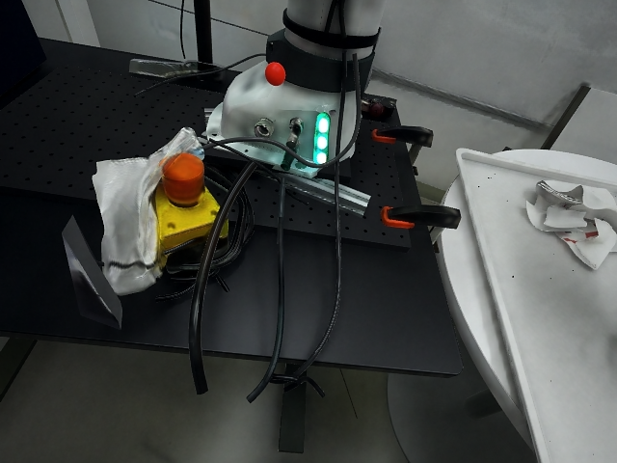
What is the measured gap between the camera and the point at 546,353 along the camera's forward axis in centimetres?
45.6

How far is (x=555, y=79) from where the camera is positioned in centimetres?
121.6

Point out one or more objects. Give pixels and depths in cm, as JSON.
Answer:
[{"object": "white towel", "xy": [593, 211], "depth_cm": 60.3}, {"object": "cable", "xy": [279, 327], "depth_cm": 30.8}]

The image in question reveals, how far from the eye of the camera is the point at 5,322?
0.303 metres

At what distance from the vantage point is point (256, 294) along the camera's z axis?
362mm

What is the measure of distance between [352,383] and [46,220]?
0.990 metres

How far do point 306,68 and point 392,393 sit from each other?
3.441ft

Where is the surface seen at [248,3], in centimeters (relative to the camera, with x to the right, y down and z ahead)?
(-26.2, -99.3, 141.0)

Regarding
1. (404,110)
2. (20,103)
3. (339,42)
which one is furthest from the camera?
(404,110)

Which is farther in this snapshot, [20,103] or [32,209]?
[20,103]

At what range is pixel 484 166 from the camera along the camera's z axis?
74.6 centimetres

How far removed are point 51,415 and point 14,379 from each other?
0.542 feet

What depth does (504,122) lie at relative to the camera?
1.383 m

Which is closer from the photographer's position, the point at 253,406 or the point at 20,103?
the point at 20,103

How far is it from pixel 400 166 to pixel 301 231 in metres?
0.252

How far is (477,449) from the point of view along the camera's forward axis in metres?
1.005

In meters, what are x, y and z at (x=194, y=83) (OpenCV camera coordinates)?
(-0.225, -0.291, 0.637)

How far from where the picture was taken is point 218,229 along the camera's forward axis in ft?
1.024
